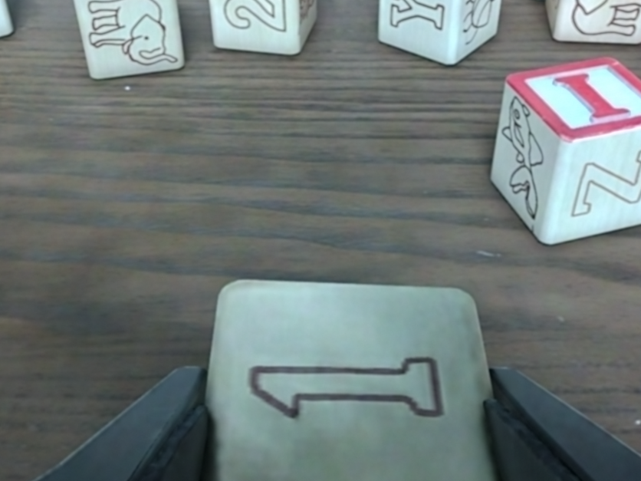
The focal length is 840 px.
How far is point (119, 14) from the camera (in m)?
0.25
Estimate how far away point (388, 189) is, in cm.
22.0
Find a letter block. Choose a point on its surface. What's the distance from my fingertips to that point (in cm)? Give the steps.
Where the fingertips would meet: pixel (343, 412), depth ≈ 9.7 cm
Letter block: pixel (137, 40), depth ≈ 25.9 cm
Forward = object depth - fingertip depth = 25.9 - 9.7 = 16.2 cm
Right of the fingertips ≈ -5.7 cm
Down from the fingertips ≈ -8.5 cm
Straight-line distance = √(forward² + right² + down²) = √(16.2² + (-5.7)² + (-8.5)²) = 19.2 cm
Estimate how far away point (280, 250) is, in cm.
20.3
